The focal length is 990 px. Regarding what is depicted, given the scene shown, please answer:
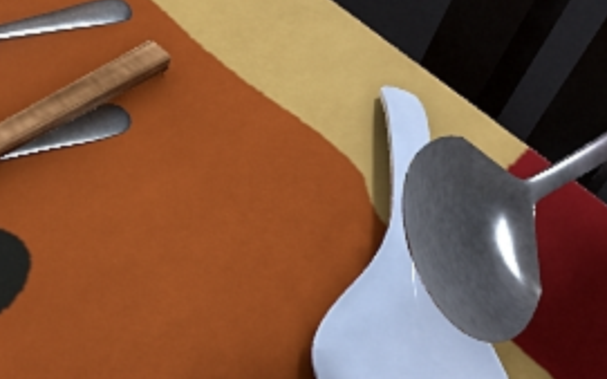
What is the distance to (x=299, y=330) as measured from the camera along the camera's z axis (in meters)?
0.295

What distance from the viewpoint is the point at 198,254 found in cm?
30.1

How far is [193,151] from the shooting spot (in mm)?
328

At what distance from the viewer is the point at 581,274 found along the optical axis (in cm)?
34.2

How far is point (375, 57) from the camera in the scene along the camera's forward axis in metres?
0.386

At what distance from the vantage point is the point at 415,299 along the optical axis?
307mm

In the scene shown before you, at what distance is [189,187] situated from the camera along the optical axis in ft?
1.041

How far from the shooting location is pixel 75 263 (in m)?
0.286

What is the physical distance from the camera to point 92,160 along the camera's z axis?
31.3cm
